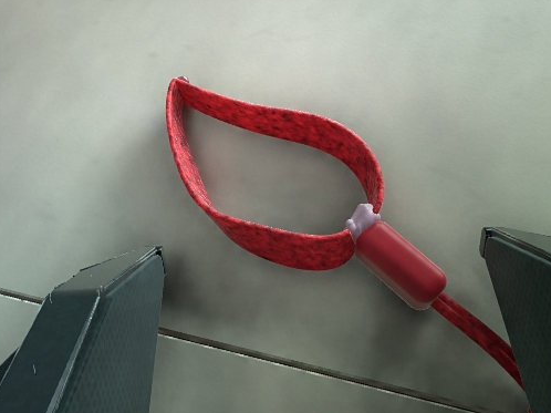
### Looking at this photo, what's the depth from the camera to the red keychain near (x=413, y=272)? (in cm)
10.0cm

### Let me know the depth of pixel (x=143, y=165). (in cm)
12.2cm

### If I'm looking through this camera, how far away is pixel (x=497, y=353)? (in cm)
9.7cm

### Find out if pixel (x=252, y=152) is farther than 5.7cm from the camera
Yes

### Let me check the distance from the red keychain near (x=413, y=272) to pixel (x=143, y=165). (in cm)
6.0cm

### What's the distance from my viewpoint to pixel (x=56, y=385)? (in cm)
6.1cm

